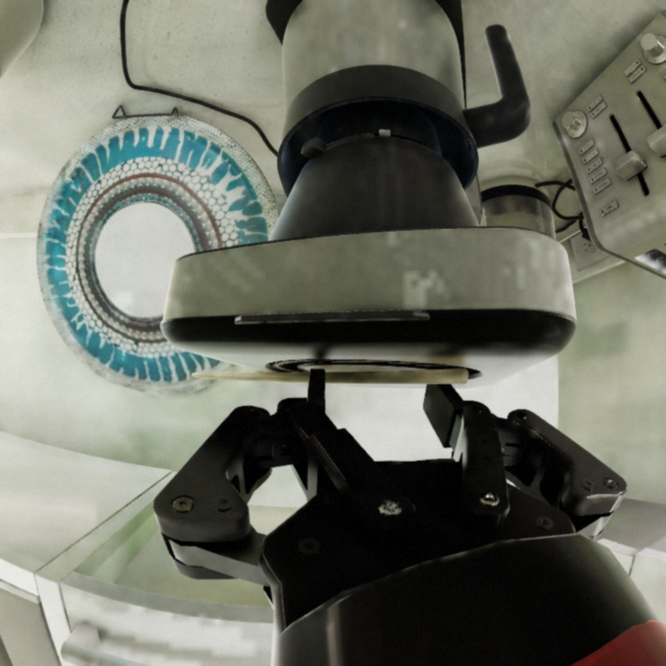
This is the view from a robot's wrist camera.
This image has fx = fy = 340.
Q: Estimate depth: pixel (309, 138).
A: 21.0 centimeters
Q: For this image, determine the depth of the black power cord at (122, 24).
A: 18.8 centimeters
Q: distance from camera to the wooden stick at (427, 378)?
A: 14.3 centimeters
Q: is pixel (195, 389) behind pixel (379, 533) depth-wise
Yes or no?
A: yes
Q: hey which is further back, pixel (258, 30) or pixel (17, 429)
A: pixel (17, 429)
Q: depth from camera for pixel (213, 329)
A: 11.8 centimeters
